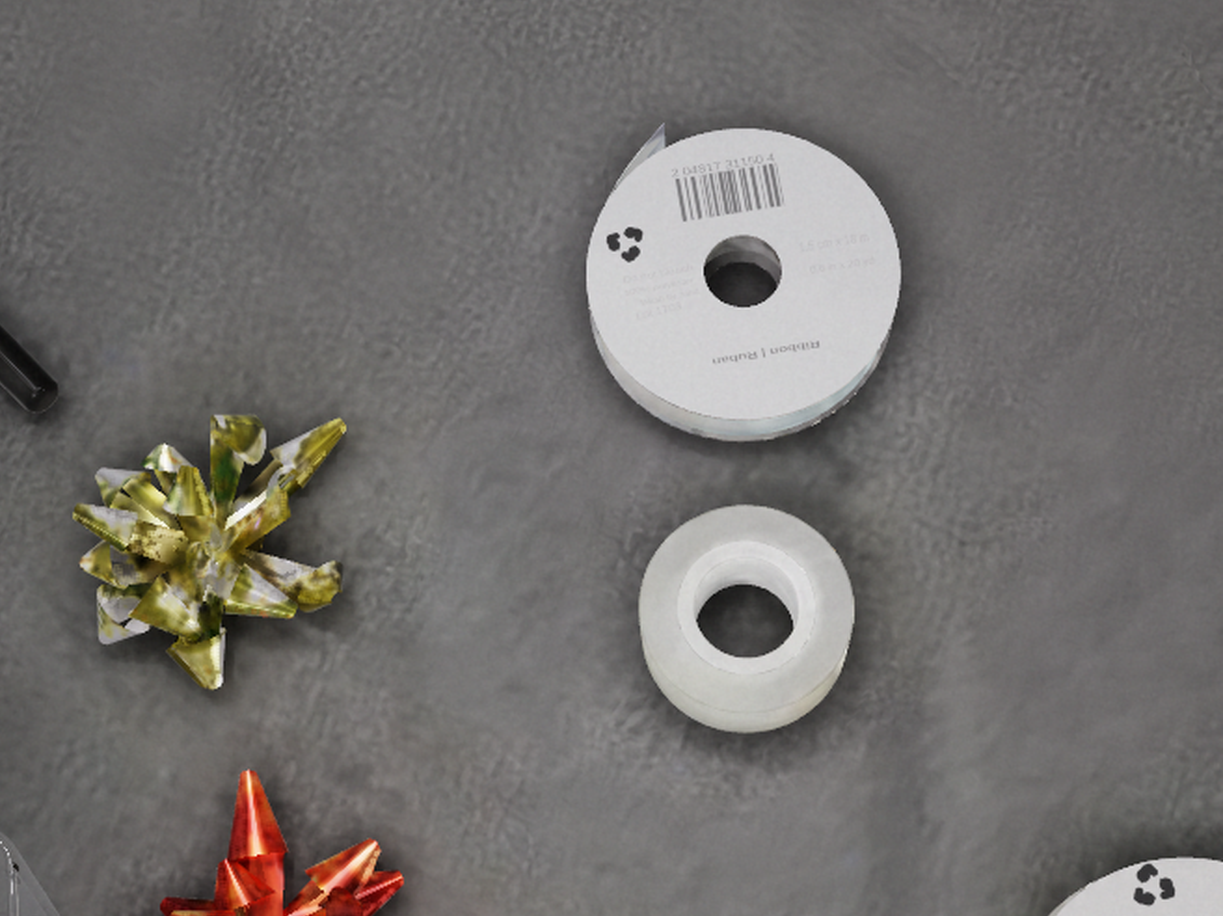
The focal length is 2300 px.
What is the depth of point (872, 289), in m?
0.600
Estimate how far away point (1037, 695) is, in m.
0.586
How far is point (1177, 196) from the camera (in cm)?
62.2
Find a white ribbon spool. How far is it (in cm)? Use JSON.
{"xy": [849, 265], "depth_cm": 60.2}
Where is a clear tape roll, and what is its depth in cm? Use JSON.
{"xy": [801, 583], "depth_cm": 57.0}
